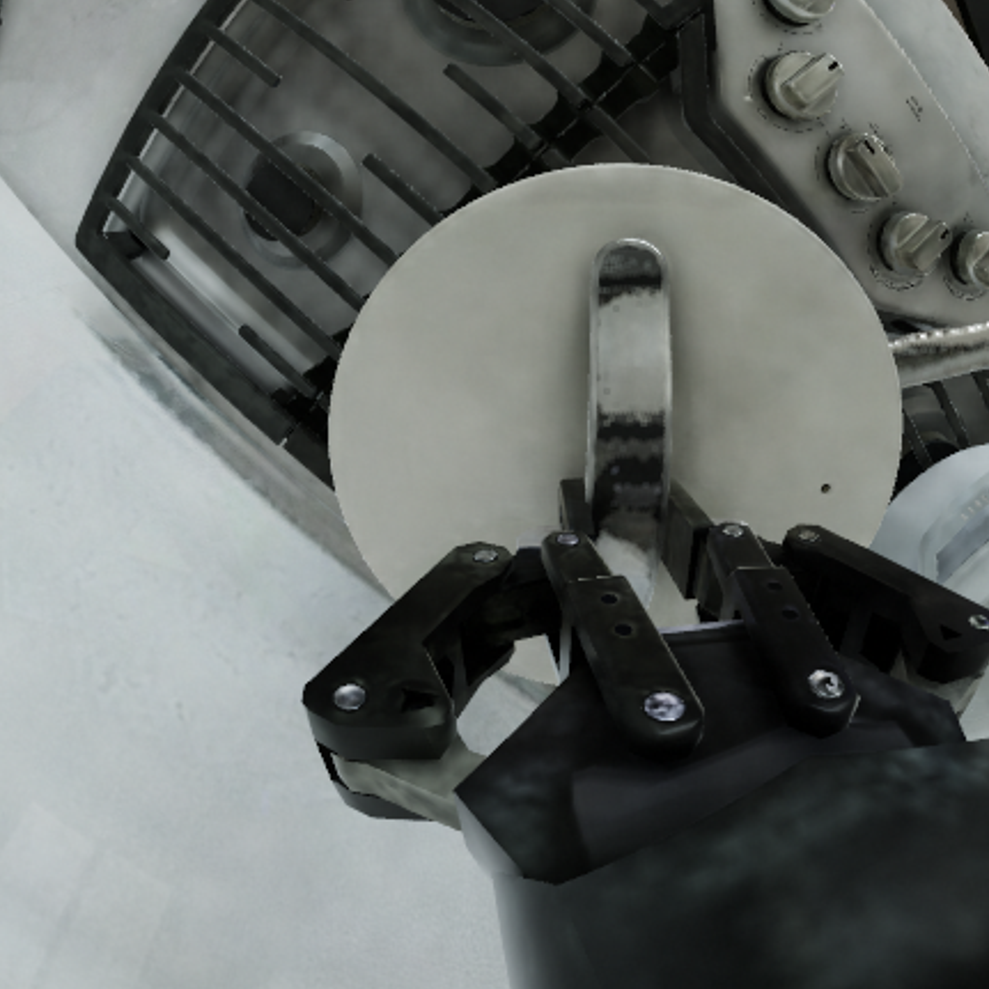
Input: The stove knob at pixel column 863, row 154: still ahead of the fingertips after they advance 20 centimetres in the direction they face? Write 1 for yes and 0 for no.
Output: 0
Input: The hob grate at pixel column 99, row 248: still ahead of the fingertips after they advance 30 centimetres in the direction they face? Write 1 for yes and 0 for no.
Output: 0
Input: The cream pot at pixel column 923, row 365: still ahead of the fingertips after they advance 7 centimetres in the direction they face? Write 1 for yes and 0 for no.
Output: 0
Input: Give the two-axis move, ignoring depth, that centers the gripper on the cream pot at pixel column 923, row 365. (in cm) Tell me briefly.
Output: Shift 15 centimetres right and 4 centimetres up.
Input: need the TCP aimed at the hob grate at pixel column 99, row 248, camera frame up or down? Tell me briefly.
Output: Up, in the camera frame.
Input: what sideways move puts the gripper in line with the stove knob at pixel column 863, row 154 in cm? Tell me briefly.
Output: 17 centimetres right, more or less.
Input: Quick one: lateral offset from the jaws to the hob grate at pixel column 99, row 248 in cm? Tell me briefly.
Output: Roughly 33 centimetres left.
